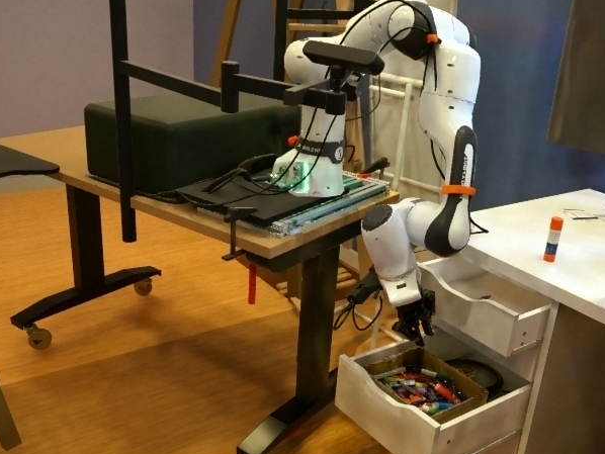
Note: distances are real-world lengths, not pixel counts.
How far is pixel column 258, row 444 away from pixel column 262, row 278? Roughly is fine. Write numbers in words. four feet
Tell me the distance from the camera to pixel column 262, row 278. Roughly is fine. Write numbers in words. ten feet
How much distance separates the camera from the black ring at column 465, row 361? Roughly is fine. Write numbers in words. six feet
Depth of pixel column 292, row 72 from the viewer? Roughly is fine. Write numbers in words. five feet
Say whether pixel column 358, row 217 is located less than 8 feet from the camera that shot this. yes
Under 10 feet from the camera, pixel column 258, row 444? yes
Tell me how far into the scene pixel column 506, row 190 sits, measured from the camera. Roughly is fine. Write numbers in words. eight feet
